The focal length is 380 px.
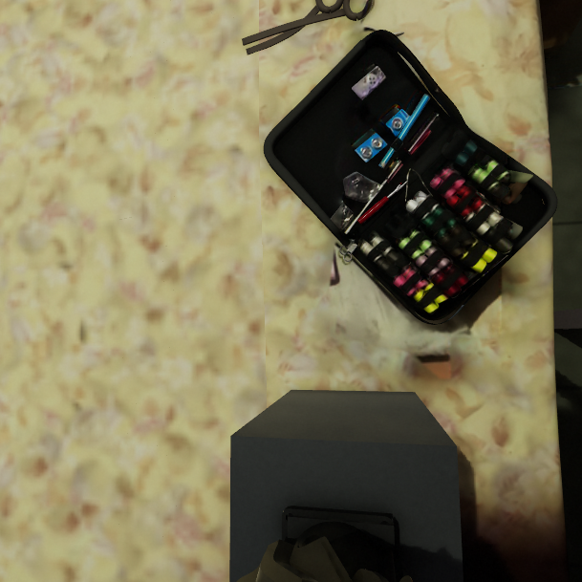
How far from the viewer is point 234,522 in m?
0.246

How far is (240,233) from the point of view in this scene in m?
0.463

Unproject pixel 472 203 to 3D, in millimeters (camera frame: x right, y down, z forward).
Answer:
(194, -94, 412)

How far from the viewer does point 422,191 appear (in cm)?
42.3

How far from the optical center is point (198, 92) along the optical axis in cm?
47.9

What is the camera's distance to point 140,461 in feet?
1.542

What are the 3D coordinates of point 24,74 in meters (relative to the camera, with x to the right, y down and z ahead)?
(-0.369, -0.300, 0.535)

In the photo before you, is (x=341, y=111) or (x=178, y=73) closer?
(x=341, y=111)

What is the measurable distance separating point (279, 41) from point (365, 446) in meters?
0.460

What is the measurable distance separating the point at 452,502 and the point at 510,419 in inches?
9.38

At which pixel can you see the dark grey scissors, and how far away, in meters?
(308, 19), 0.457 meters

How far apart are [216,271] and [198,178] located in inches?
4.62

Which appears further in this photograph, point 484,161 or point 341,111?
point 341,111

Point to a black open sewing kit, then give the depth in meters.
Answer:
(384,140), 0.432 meters

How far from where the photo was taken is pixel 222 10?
48.4 centimetres

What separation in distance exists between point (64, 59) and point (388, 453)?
0.623 m

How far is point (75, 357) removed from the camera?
0.492m

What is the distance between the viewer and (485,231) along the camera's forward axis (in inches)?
15.26

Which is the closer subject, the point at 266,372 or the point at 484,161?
the point at 484,161
